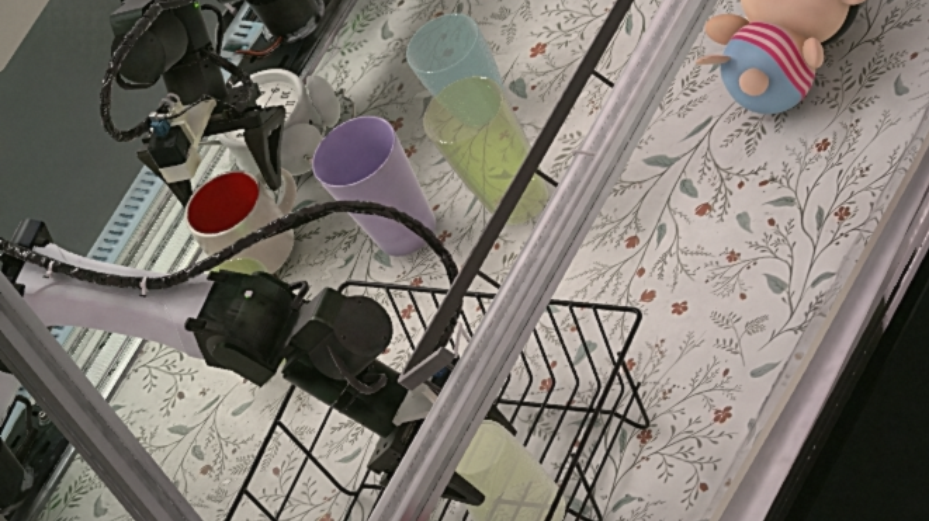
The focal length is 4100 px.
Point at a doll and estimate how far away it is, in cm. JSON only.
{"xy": [763, 79], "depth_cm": 387.5}
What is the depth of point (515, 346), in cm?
331.4
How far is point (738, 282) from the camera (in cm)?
382.0
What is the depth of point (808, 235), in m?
3.82
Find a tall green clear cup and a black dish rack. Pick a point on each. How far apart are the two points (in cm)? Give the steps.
Tall green clear cup: at (461, 114), depth ~ 395.1 cm
Black dish rack: at (621, 361), depth ~ 365.6 cm
Gap in the image plane ~ 28.3 cm
Depth gap = 395.1 - 365.6 = 29.5 cm
Total distance = sqrt(gap in the image plane**2 + depth gap**2) = sqrt(28.3**2 + 29.5**2) = 40.9 cm
